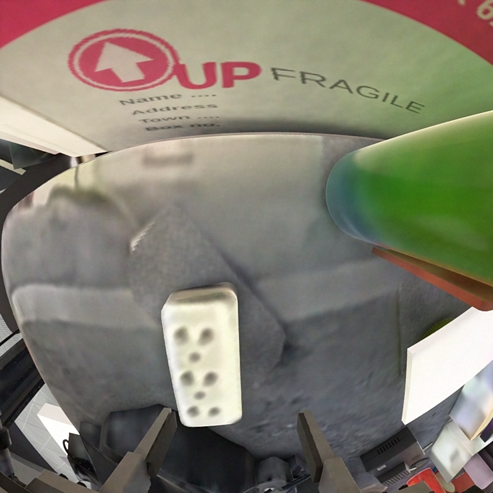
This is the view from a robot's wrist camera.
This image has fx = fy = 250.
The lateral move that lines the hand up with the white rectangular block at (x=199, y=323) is 2.3 cm to the left.
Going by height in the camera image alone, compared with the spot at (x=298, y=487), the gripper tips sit higher.
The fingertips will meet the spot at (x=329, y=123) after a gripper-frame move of 6.1 cm to the right, 18.2 cm up and 2.5 cm forward.
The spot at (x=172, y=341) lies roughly 6.5 cm from the fingertips.
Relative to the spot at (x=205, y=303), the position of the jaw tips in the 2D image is lower.
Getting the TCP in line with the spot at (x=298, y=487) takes 6.9 cm to the right and 19.0 cm down.
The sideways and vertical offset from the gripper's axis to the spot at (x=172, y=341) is 4.2 cm to the left and 3.9 cm up.
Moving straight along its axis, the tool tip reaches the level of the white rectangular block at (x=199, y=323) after 2.7 cm.
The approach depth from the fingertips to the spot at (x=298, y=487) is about 9.4 cm.
